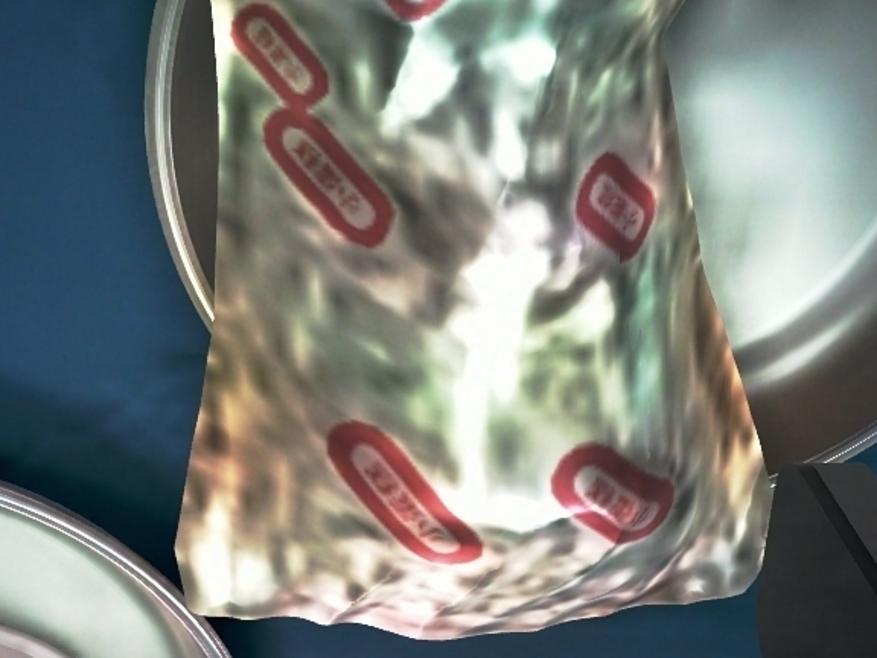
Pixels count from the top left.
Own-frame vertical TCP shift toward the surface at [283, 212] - Up
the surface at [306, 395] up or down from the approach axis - Down
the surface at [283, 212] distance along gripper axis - 55 mm
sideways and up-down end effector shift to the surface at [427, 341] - 9 mm to the right / 0 mm up
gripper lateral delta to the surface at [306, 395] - 7 mm to the left
